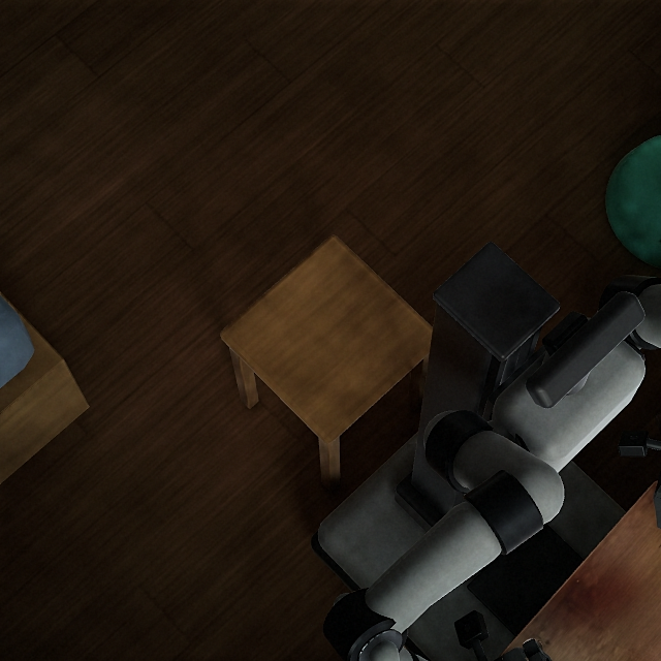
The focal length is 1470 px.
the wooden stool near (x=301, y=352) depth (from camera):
2.73 m
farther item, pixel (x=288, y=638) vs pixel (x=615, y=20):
pixel (x=615, y=20)
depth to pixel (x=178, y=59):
3.43 m
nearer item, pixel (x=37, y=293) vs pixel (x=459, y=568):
pixel (x=459, y=568)
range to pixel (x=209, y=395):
3.14 m
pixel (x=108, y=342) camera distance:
3.18 m
